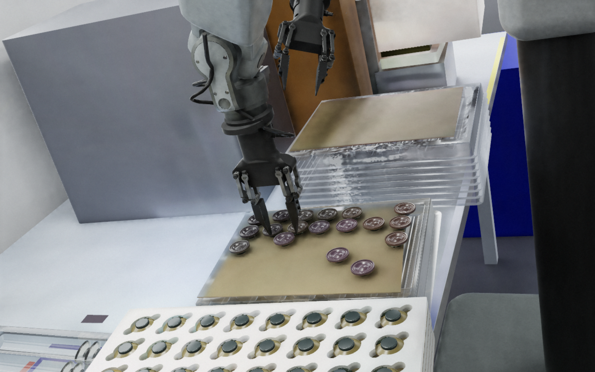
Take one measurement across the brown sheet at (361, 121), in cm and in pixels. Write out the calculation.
Actual span ≈ 27.8 cm
Opposite edges: (303, 128), (458, 111)
Span in the image = √((458 - 303)² + (128 - 111)²) = 156 px
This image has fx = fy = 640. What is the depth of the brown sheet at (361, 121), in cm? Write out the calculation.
Distance from the camera = focal length × actual span / span in the image = 640 × 27.8 / 156 = 114.1 cm
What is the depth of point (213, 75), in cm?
81.2
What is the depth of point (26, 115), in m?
1.347
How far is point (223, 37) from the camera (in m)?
0.757
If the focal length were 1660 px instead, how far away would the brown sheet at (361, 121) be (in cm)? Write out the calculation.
Distance from the camera = focal length × actual span / span in the image = 1660 × 27.8 / 156 = 295.8 cm
